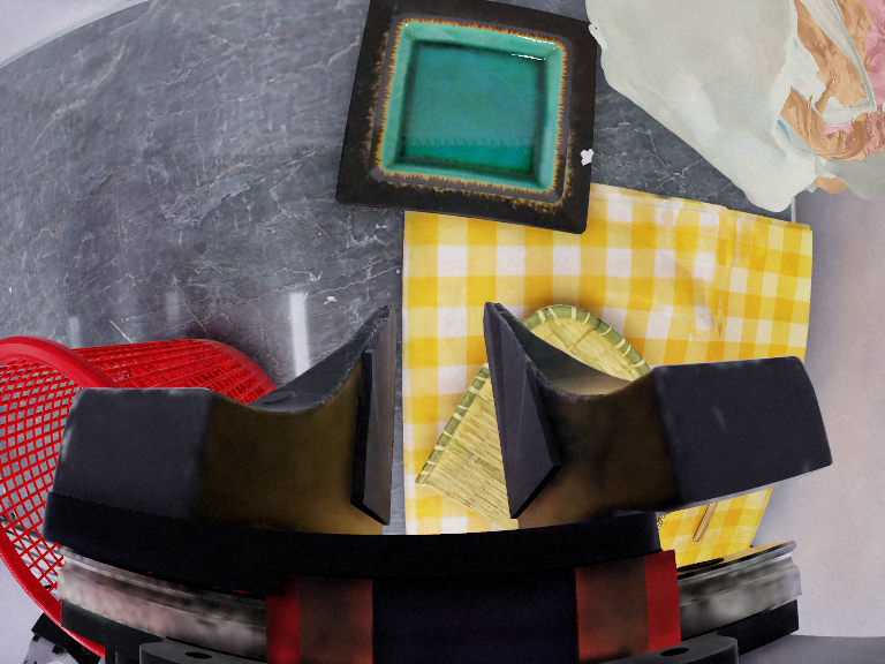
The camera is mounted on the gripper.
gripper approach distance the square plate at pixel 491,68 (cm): 29
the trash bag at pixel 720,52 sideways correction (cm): right: 19
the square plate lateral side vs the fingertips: right
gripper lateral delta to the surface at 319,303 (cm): left: 10
